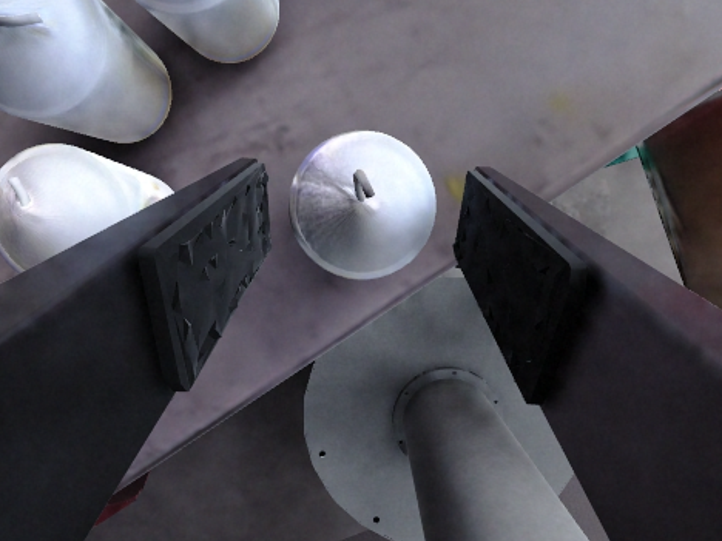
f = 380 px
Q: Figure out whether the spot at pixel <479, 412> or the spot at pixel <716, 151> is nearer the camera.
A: The nearer one is the spot at pixel <716, 151>.
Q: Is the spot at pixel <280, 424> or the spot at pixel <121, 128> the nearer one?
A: The spot at pixel <121, 128>, by the look of it.
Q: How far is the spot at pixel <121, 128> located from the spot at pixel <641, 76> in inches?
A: Approximately 6.7 inches.
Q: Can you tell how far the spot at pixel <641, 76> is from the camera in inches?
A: 5.0 inches or so.
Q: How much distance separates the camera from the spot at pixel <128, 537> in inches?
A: I'd say 39.8 inches.
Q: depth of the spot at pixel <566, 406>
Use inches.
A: Its depth is about 1.8 inches.
